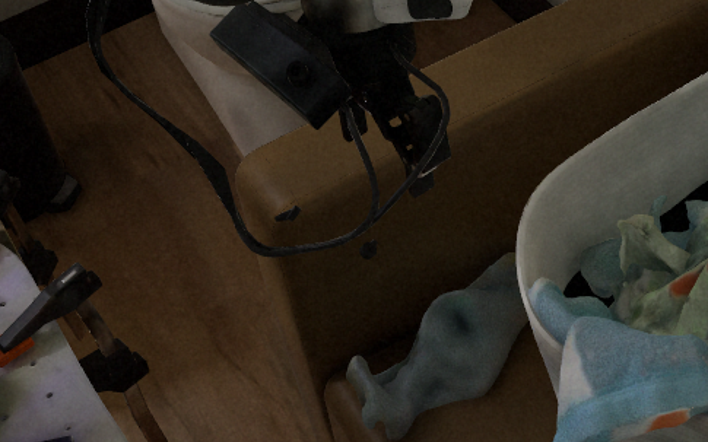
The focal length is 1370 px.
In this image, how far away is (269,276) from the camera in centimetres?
138.7

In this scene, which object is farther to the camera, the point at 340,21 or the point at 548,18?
the point at 548,18

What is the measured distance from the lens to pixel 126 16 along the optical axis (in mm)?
2700

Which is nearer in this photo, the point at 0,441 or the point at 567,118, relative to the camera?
the point at 0,441

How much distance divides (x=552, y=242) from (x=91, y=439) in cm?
40.0

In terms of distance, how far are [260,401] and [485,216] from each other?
0.71 meters

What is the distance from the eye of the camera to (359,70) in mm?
1023

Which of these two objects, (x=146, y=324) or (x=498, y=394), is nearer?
(x=498, y=394)

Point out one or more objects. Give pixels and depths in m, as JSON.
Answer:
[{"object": "blue grey cloth", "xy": [454, 330], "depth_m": 1.373}]

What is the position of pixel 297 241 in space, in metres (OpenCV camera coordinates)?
(-0.054, 0.019, 1.295)

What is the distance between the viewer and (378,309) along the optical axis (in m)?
1.41

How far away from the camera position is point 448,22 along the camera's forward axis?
2.54 m

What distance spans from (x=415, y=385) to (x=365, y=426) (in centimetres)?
7.0

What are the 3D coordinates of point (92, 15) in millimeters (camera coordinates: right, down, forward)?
(-179, -141, 932)

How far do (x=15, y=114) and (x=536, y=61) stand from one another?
3.784 ft

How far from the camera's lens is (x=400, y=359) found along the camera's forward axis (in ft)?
4.70

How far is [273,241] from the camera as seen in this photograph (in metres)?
1.29

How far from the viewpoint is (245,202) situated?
1.32 m
